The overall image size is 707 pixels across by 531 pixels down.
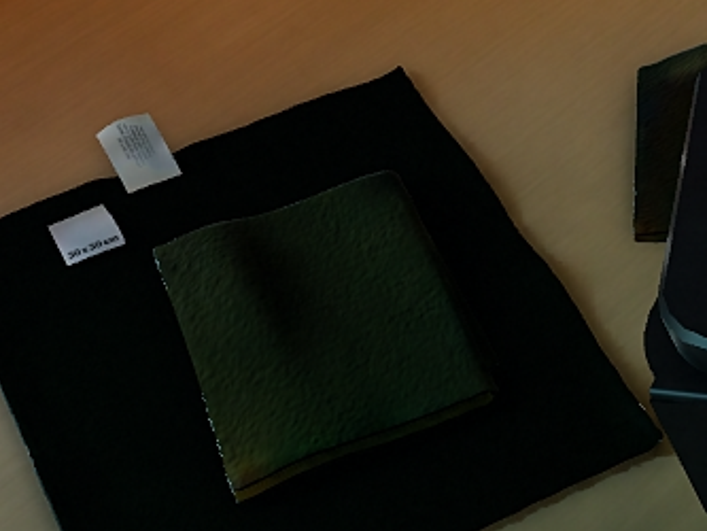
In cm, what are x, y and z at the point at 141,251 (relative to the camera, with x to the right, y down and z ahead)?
(-12.3, -0.8, 103.1)

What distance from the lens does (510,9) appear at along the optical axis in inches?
45.61

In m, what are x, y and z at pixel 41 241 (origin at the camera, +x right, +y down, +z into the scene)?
(-0.182, -0.014, 1.039)

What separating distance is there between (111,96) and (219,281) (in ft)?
0.634

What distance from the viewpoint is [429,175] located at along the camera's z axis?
1064 mm

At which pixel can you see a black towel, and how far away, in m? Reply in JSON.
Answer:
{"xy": [39, 311], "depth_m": 1.007}

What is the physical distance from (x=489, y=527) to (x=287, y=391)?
0.130m

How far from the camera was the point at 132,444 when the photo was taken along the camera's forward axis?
94.9 cm

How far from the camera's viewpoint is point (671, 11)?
1.154 meters

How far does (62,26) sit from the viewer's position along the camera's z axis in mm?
1157

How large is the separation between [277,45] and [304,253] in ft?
0.627

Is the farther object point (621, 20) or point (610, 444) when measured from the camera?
point (621, 20)

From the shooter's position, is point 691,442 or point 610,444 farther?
point 610,444

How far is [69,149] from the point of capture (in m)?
1.089

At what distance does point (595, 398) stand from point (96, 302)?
286mm

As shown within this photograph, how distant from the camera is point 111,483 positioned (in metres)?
0.935

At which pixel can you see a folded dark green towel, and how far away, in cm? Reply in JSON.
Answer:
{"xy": [270, 319], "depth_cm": 97.0}

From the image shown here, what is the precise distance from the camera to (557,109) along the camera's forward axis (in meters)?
1.101
